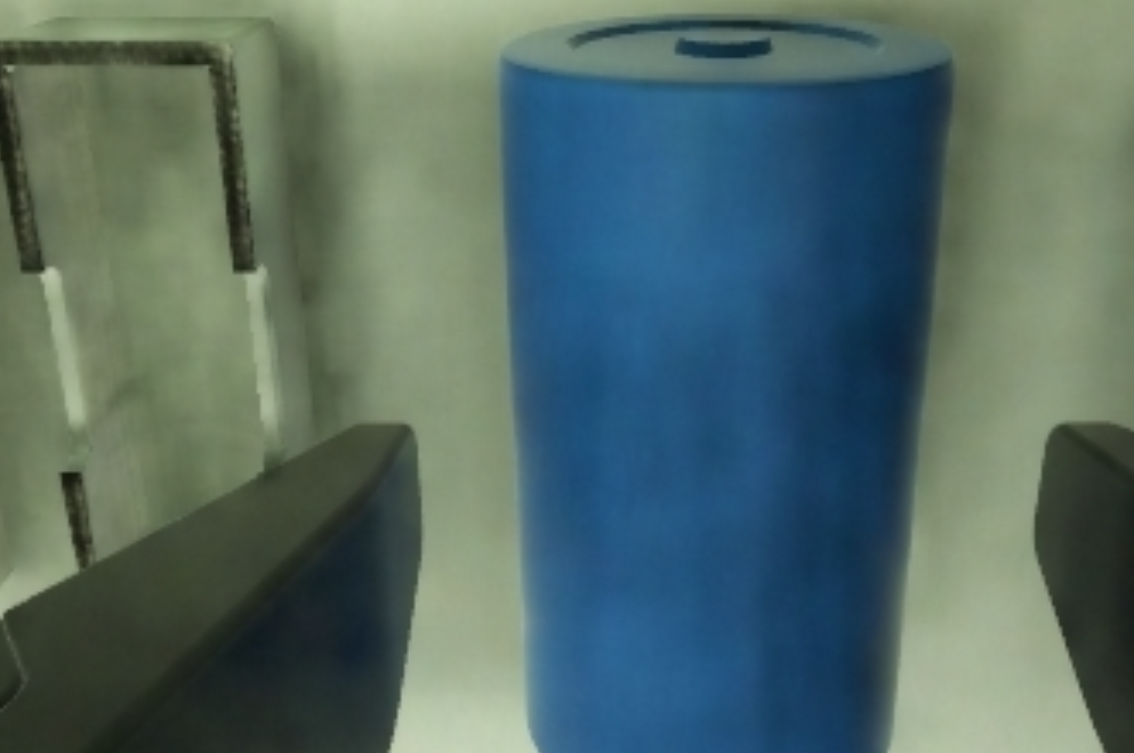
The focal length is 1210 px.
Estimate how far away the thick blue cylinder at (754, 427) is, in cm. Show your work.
Real span ≈ 3.0 cm
Endpoints: (513, 427), (921, 427)
Span in the image = 921 - 513 = 408 px
Depth = focal length * real span / span in the image = 1210 * 3.0 / 408 = 8.9 cm
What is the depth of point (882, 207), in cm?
7.7
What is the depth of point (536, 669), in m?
0.098
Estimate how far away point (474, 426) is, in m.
0.116
